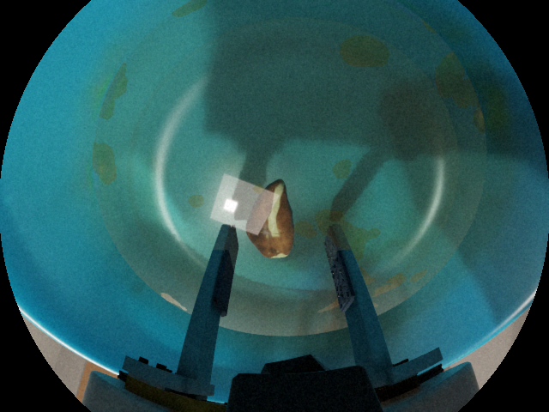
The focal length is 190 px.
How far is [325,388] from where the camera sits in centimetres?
1.9

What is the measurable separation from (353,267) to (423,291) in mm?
126

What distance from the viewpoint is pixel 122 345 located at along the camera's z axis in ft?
0.29

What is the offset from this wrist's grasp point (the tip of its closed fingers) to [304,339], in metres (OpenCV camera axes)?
(0.030, 0.132, 0.054)

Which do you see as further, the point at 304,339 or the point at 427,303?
the point at 304,339

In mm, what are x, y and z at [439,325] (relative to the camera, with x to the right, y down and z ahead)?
(157, 114, 106)

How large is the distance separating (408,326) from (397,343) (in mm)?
22

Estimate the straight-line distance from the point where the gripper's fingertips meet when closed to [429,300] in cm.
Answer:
16.2

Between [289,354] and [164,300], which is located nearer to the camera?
[164,300]

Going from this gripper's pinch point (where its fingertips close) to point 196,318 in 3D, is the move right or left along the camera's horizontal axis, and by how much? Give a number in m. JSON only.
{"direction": "left", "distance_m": 0.037}

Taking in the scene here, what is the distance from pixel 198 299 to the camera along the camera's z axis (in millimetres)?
73

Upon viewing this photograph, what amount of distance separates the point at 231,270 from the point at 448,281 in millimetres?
186

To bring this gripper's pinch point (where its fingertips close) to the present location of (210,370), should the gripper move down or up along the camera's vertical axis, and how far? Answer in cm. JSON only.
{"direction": "down", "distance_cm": 5.1}

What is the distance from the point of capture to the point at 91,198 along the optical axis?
7.7 cm

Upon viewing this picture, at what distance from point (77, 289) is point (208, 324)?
105 mm

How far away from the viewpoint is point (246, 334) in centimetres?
17.5

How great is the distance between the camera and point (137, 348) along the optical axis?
10.0 centimetres

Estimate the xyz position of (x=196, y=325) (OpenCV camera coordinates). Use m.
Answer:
(-0.032, 0.049, 0.062)

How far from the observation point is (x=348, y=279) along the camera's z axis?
8.3 cm

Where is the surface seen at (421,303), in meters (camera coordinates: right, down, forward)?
(0.145, 0.096, 0.130)

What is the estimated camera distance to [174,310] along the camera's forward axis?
5.71 inches

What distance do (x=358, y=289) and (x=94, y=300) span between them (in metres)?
0.17

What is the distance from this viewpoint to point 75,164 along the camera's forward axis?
57mm

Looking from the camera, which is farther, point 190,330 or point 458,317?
point 458,317

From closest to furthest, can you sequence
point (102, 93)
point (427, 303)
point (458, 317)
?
1. point (102, 93)
2. point (458, 317)
3. point (427, 303)

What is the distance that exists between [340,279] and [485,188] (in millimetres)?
124

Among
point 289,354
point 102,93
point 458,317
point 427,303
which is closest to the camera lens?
point 102,93
